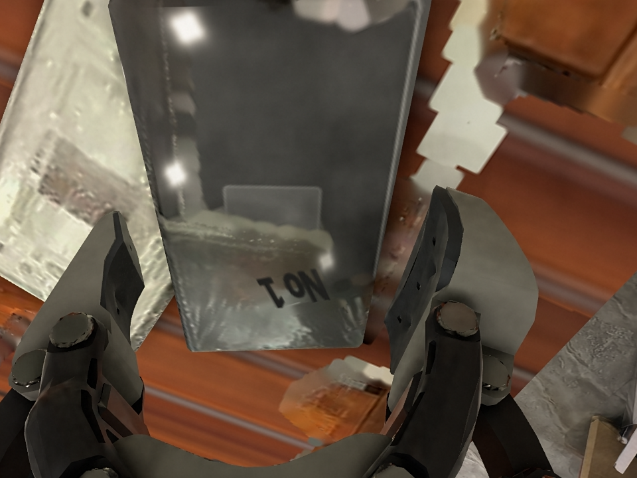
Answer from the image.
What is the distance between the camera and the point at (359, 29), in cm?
9.3 centimeters.
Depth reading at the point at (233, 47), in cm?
9.3 centimeters.
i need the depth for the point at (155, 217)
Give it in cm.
13.4 centimeters.
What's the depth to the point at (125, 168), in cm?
12.6 centimeters.
